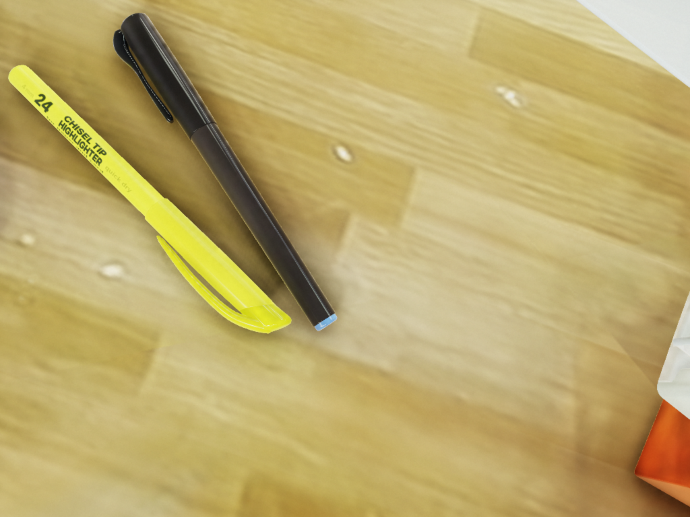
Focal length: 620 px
How far off is the surface at (534, 404) from whoever took this picture (cm)? No need to be exact. Don't use digits.
Answer:
Twenty-three centimetres
How far off is the black pen at (261, 230) from whoever took this picture (cm)? No need to be exact. Don't use digits.
Answer:
Twenty-two centimetres
How far off is the surface at (337, 374) from whoever took this picture (cm)? No need to be exact. Don't use digits.
Answer:
Twenty-three centimetres
How far off is the surface at (255, 126) from whoever took this picture (cm)? No need to be exact. Don't use digits.
Answer:
Twenty-four centimetres
How far off is the surface at (254, 487) from whoever took this picture (cm)? No need to be exact. Don't use digits.
Answer:
Twenty-one centimetres
How far off is the surface at (347, 167) from whoever took this picture (cm)? No need to be exact. Don't use digits.
Answer:
Twenty-four centimetres
